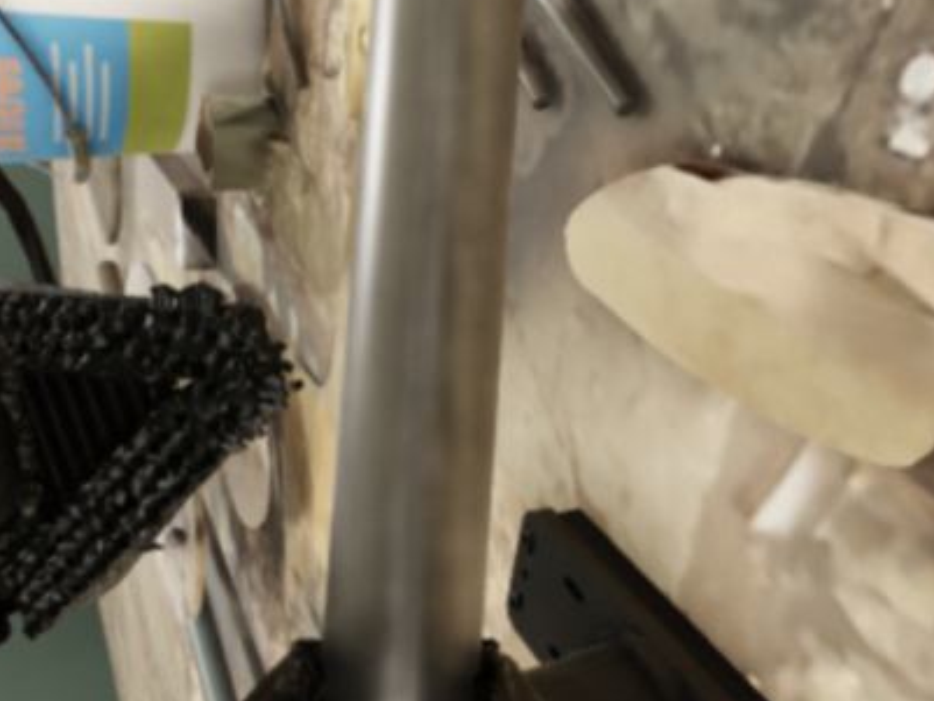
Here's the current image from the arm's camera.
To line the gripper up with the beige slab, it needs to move 9 cm to the right.
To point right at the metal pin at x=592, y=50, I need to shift 6 cm to the right and 4 cm up.
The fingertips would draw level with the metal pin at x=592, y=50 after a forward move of 30 cm.
